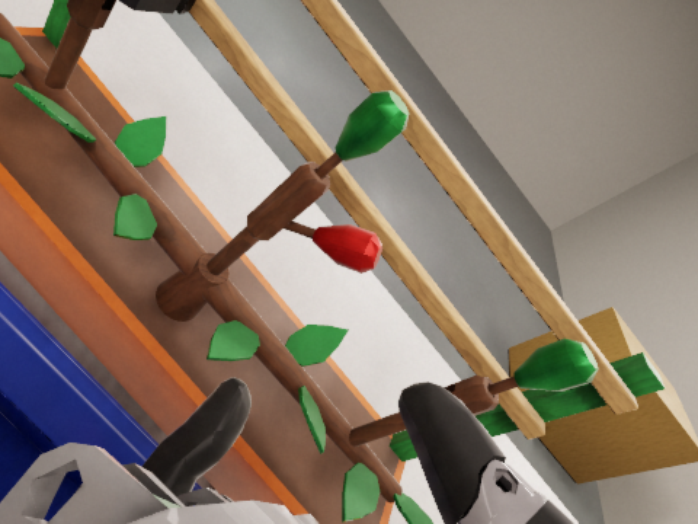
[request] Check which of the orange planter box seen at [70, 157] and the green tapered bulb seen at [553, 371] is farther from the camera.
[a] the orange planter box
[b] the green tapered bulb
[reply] a
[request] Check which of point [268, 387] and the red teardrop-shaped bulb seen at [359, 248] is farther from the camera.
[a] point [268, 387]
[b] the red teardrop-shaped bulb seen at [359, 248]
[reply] a
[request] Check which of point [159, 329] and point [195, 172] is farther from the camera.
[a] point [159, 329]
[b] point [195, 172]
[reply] b
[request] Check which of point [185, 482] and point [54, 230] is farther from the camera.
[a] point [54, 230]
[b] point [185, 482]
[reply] a
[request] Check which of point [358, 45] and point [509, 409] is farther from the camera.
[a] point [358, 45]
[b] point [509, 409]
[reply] b
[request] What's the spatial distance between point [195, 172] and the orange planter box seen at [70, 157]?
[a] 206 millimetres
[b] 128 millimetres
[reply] b
